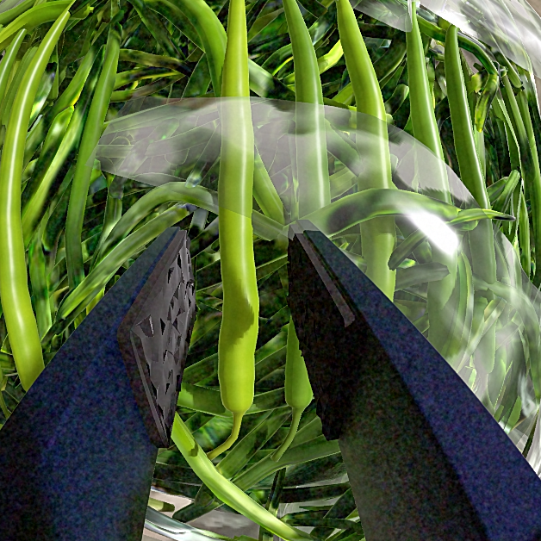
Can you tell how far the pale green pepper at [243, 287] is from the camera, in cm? About 10.9 centimeters
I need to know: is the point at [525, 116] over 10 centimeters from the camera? Yes
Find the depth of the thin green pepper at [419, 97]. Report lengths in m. About 0.115 meters
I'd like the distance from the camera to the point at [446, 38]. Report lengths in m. About 0.120 meters
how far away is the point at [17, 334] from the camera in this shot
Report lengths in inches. About 4.0 inches
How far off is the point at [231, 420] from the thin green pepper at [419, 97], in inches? About 7.7 inches
